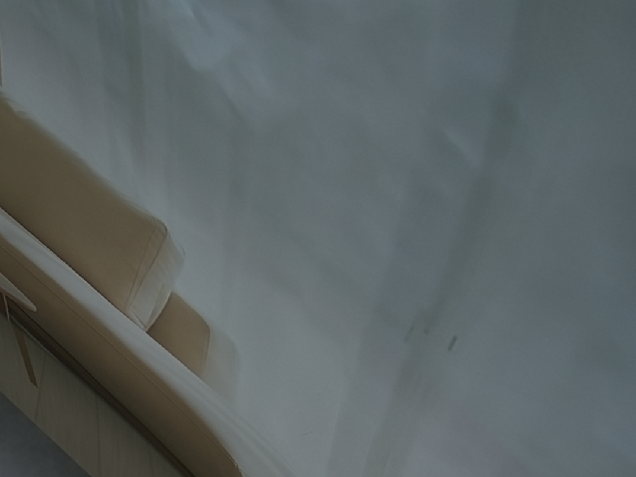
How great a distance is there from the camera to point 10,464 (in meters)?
2.46

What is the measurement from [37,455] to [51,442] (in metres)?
0.04

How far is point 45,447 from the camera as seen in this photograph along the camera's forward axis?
2.48 metres

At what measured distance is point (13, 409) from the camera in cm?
252.2

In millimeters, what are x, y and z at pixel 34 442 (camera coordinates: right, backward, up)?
(-522, -2484, -377)

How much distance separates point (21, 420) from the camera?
8.232ft

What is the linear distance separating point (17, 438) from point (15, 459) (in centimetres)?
4.3

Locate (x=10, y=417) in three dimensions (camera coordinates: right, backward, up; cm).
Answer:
(-57.2, -251.2, -33.4)

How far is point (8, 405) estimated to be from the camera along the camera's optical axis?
8.285 feet

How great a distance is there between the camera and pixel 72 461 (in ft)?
8.09

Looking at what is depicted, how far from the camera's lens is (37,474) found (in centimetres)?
244.8

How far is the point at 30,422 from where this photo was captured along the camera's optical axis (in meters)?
2.51

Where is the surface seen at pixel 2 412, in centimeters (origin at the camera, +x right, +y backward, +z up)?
(-59.0, -251.6, -32.5)

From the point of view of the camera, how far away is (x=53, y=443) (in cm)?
248.5
